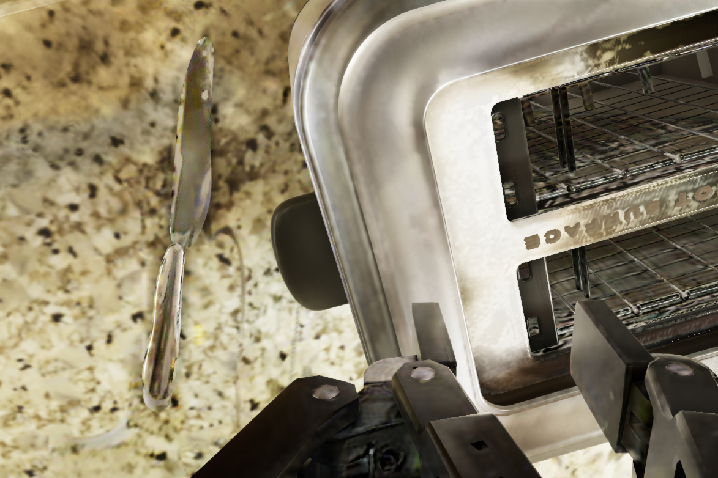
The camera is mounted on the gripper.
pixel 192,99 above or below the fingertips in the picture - above
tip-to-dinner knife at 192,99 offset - 0.135 metres to the left, then 0.043 metres up, then 0.219 metres forward
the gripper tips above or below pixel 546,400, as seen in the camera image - above
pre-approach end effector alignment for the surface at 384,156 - 0.031 metres to the left, then 0.041 metres up
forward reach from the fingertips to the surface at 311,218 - 0.090 metres
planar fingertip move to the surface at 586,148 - 0.059 metres to the right, then 0.028 metres up
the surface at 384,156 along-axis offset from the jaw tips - 0.035 metres
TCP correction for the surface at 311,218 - 0.059 metres to the left, then 0.008 metres up
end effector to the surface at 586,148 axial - 0.133 metres
